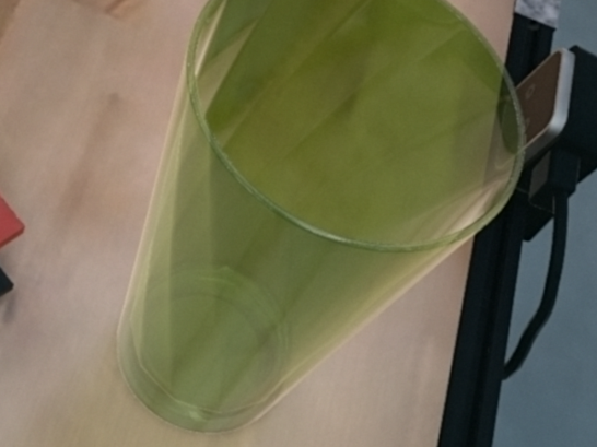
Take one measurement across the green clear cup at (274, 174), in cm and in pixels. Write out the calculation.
True span ≈ 8.1 cm
Edges: (182, 67), (387, 306)
Span in pixels = √((387 - 182)² + (306 - 67)²) = 315 px
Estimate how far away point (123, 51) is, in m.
0.489
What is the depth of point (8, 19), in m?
0.481
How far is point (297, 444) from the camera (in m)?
0.425
